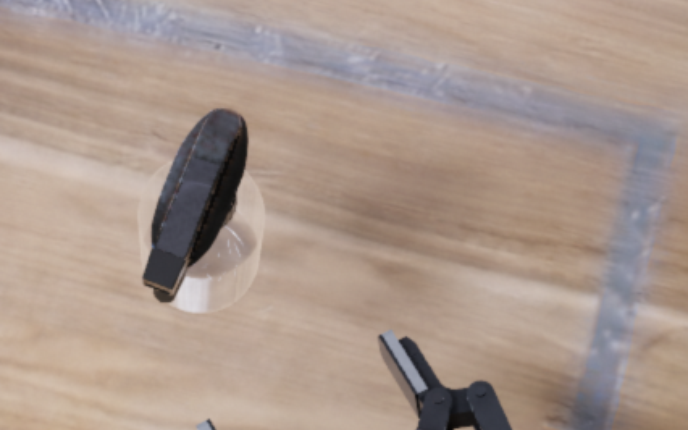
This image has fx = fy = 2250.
Straight-line distance, the black spray cap at <209, 193> to the spot at <601, 414>: 11 in.
The z-distance from the camera to the spot at <601, 414> is 45 in.
The black spray cap at <209, 193> appears at a camera distance of 38 in.
The distance from the camera to the spot at <88, 94> is 46 in.
As far as I can tell, the spot at <344, 320> is 45 in from the camera.
From the lens, the spot at <453, 7> is about 47 in away.
The camera's distance to the spot at <194, 346> comes out to 45 in.
